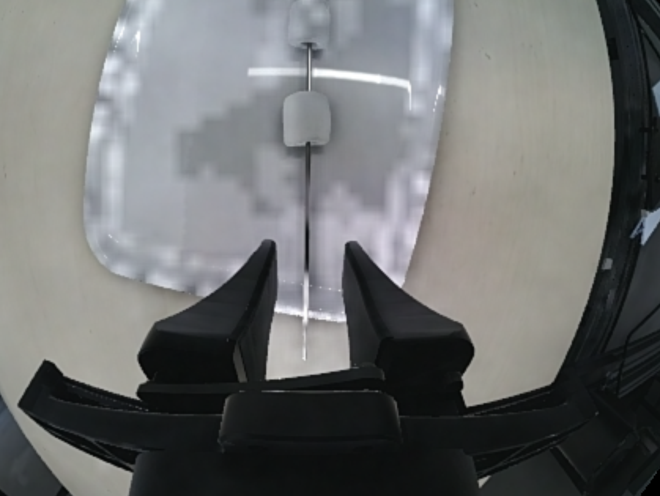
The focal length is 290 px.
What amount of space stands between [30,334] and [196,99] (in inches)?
10.46

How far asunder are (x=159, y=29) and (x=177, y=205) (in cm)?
10.8

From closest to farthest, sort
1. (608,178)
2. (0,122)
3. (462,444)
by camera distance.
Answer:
(462,444), (0,122), (608,178)

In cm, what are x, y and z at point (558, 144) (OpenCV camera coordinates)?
(17.0, -7.3, 16.0)

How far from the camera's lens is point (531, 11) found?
0.13 metres

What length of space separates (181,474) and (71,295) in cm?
21.6

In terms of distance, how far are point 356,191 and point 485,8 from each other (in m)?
0.16

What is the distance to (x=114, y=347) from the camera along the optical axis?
6.64 inches

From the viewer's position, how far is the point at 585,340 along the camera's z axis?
0.911 ft

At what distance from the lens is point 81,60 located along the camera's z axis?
11.2 cm

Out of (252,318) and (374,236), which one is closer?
(252,318)

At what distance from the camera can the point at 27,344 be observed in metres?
0.16

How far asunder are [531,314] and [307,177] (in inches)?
8.07

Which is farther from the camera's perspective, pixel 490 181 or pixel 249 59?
pixel 490 181

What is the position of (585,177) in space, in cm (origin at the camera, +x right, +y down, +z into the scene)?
(21.0, -5.4, 17.0)

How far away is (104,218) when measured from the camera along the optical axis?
0.14 m

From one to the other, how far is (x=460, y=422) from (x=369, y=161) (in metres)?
0.13

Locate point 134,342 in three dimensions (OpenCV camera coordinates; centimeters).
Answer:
(-13.8, 7.0, 16.9)

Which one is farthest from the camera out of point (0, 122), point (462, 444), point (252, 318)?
point (0, 122)

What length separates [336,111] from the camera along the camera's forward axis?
0.14 m

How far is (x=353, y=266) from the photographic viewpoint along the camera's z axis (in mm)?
99

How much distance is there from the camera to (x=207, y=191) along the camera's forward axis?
0.14 metres

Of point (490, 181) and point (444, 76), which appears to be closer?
point (444, 76)
